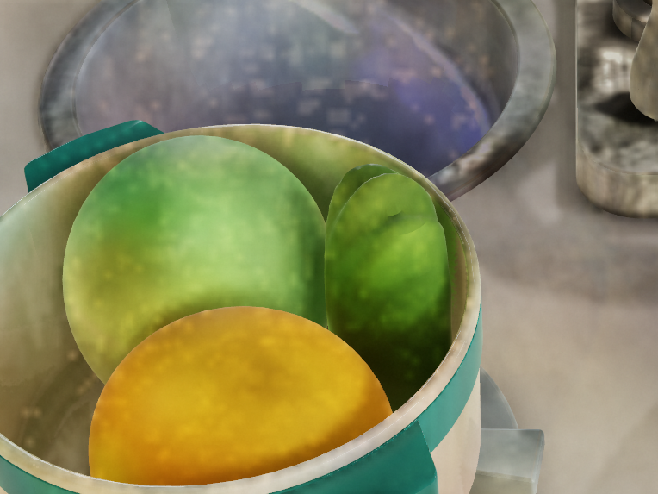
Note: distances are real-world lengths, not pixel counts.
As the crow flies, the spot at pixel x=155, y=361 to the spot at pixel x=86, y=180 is 8 cm.
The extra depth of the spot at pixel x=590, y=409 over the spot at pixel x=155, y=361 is 10 cm.
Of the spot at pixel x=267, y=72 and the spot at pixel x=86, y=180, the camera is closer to the spot at pixel x=86, y=180.
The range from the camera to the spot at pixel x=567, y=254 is 62 cm.
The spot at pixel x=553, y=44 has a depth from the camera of 69 cm.
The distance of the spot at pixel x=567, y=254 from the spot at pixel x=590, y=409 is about 6 cm.
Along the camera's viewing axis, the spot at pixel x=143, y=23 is 74 cm out.
